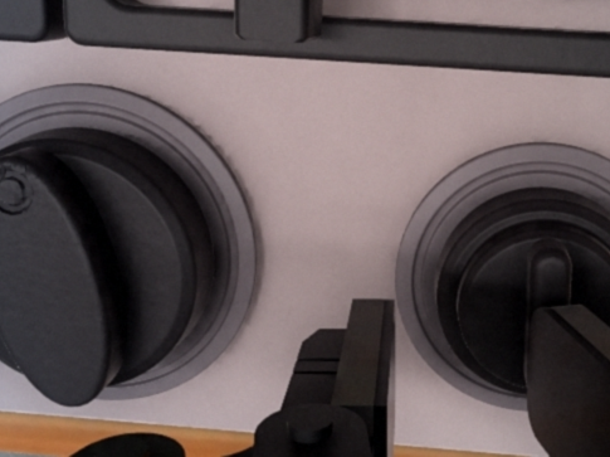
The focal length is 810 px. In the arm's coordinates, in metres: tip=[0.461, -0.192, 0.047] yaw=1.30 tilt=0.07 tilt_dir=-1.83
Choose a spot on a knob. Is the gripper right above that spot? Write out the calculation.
Knob: pixel (126, 197)
Spot straight below the gripper: (470, 337)
Error right in the picture: about -0.059 m
Error up in the picture: about 0.023 m
Picture right, in the arm's axes = (cos(yaw), sin(yaw)) = (cos(1.30), sin(1.30)) = (0.267, 0.964)
Picture up, in the arm's axes = (-sin(yaw), cos(yaw)) = (-0.964, 0.267)
Move = error right * picture right + error up * picture up = -0.059 * (0.267, 0.964) + 0.023 * (-0.964, 0.267) = (-0.038, -0.051) m
New position = tip + move = (0.461, -0.192) + (-0.038, -0.051) = (0.423, -0.243) m
Length of the move = sqrt((-0.038)^2 + (-0.051)^2) = 0.064 m
Lined up (within 0.02 m)? 0.064 >= 0.02, so no
